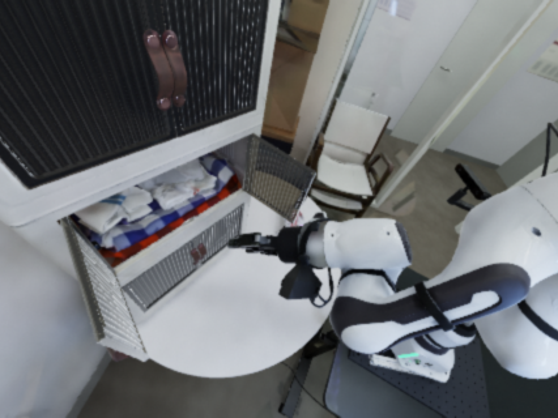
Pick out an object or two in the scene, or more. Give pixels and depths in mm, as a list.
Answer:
- folded towel (188,191): 656 mm
- blue checked cloth (113,243): 508 mm
- chair (352,180): 1668 mm

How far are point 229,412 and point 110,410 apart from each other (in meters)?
0.548

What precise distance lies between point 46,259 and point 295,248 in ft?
2.493

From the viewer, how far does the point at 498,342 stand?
0.416 meters

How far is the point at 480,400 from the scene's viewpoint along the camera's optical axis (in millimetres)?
676

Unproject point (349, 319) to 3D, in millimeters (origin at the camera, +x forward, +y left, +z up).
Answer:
(322, -105, -162)

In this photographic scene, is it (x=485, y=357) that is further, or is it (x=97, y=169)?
(x=485, y=357)

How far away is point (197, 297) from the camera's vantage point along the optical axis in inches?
30.77

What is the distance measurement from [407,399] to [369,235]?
65.8cm

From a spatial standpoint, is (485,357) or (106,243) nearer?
(106,243)

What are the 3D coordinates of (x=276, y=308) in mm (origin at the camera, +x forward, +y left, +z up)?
(804, 6, -359)

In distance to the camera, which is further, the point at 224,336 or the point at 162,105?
the point at 224,336

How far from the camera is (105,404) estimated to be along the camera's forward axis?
1.098 metres

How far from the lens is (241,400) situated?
1.187m

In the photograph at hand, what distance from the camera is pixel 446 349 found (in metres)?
0.570

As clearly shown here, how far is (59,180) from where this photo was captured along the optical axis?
0.978 feet

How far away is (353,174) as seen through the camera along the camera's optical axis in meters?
1.738

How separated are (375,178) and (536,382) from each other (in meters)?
1.222
